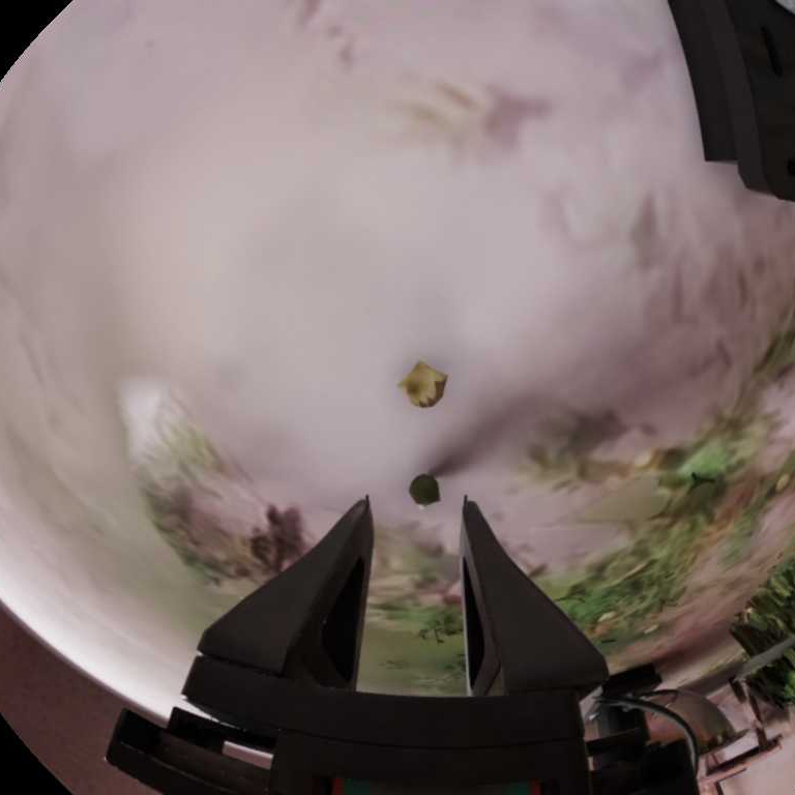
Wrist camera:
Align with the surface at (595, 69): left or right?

For the surface at (595, 69), it's right.

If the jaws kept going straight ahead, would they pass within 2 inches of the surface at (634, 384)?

no

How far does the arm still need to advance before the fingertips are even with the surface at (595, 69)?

0.5 inches ahead.

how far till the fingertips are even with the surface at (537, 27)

0.5 inches more.

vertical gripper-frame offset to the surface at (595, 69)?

Target offset 5.6 inches up.

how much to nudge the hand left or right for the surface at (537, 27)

Something like 1.4 inches right.

